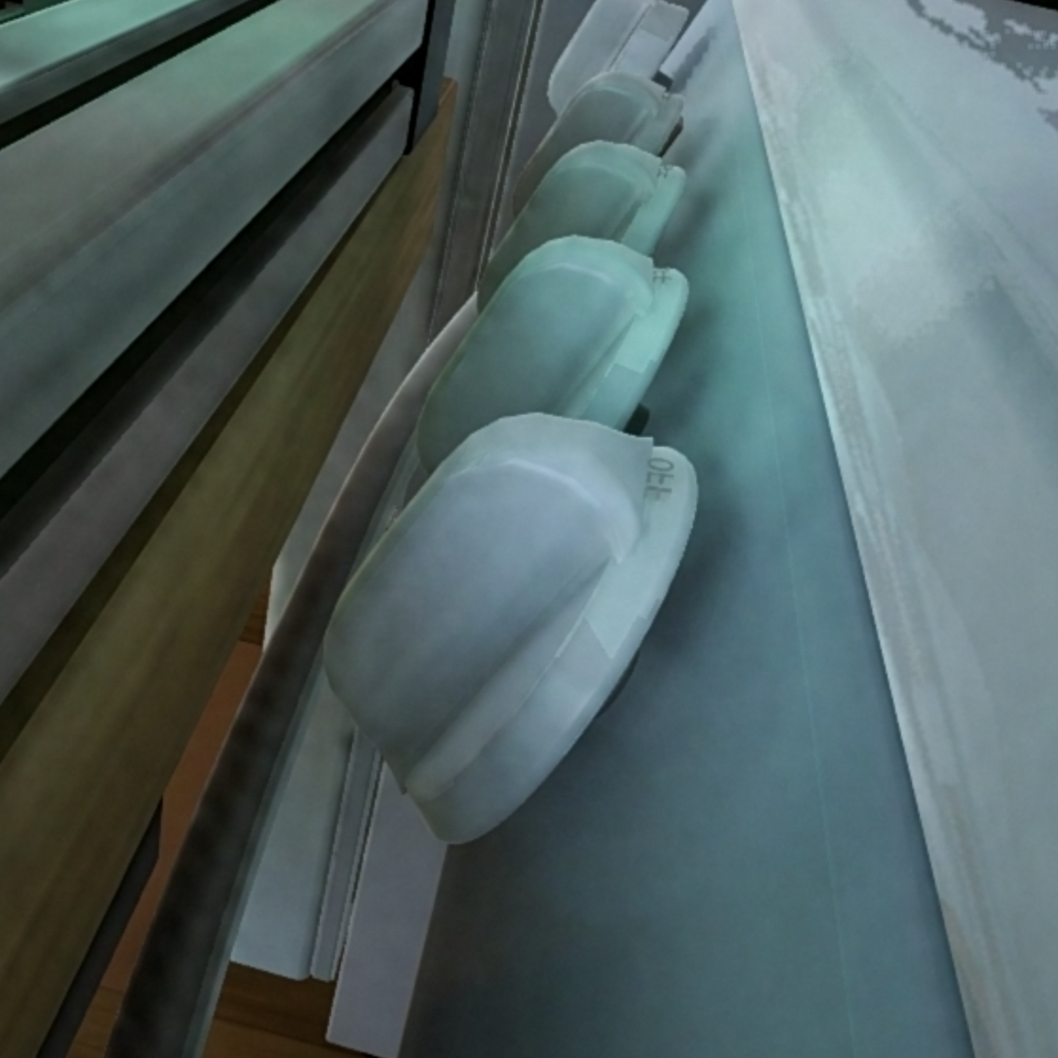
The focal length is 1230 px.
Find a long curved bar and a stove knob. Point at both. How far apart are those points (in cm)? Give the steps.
Long curved bar: pixel (216, 864), depth ≈ 22.7 cm
Stove knob: pixel (464, 604), depth ≈ 13.9 cm
Offset in the image plane ≈ 6.8 cm
Depth offset = 22.7 - 13.9 = 8.8 cm
Distance = √(offset in the image plane² + depth offset²) = √(6.8² + 8.8²) = 11.1 cm
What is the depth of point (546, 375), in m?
0.196
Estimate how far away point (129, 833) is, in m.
0.149
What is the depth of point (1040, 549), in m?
0.081
